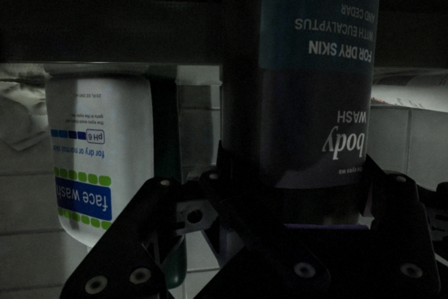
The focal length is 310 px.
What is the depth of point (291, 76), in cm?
11.8
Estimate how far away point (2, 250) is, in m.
0.383
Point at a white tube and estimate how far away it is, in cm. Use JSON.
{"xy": [430, 95], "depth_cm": 22.6}
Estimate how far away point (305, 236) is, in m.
0.094
